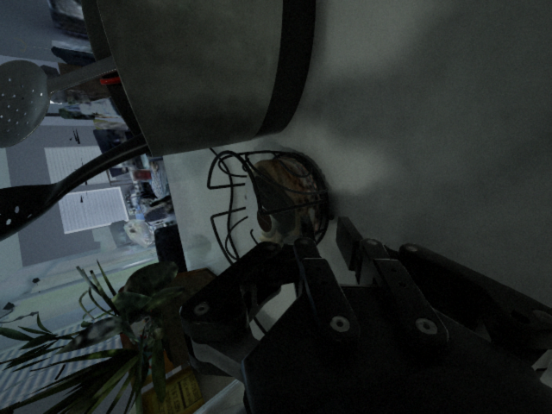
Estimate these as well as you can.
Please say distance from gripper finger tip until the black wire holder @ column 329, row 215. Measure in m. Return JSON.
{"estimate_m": 0.050}

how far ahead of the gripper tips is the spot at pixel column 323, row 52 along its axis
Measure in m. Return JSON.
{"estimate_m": 0.080}

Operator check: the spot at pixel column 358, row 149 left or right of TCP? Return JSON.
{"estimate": "right"}

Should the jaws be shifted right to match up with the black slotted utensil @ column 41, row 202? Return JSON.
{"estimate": false}

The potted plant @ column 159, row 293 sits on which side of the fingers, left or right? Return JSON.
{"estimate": "left"}

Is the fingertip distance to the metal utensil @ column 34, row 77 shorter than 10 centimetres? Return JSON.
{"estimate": false}

